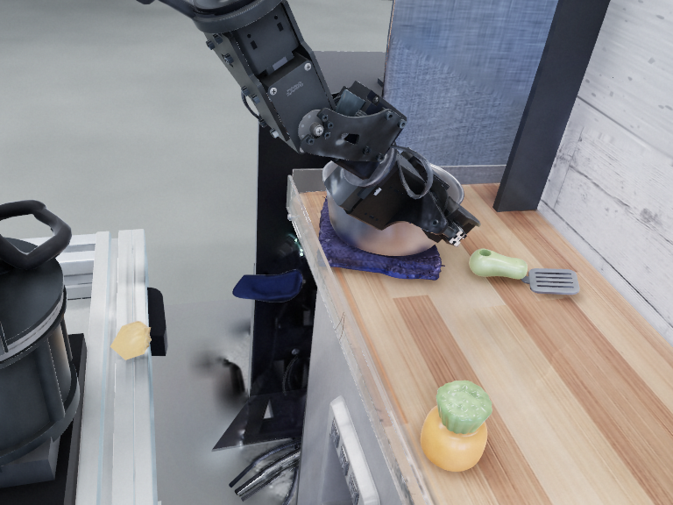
Query: Find the true width of the toy at <456, 438>.
Result: About 3.6 centimeters across.
Query: the depth at the spatula at <482, 259>?
Result: I'd say 49.4 centimeters.
Query: What's the spatial distance between the spatula at <482, 259> and the toy at <456, 438>?
Result: About 19.5 centimeters apart.
Query: From where this photo was taken, how far away is the toy at <456, 438>?
Result: About 33.6 centimeters.
